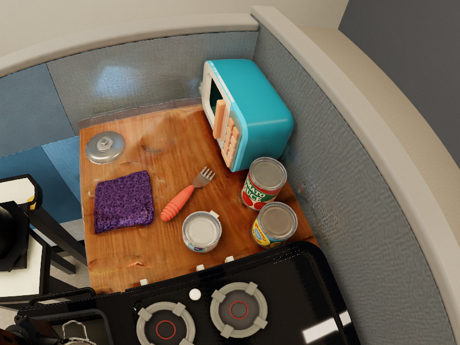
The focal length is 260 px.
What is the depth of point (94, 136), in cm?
55.7
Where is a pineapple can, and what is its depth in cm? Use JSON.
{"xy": [272, 223], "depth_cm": 43.1}
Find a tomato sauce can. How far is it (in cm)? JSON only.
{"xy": [260, 173], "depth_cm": 44.6}
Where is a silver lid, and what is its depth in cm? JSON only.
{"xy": [103, 144], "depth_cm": 53.3}
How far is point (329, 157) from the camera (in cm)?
39.6
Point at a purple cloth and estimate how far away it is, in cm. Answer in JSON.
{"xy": [127, 208], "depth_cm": 46.8}
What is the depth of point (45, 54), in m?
0.381
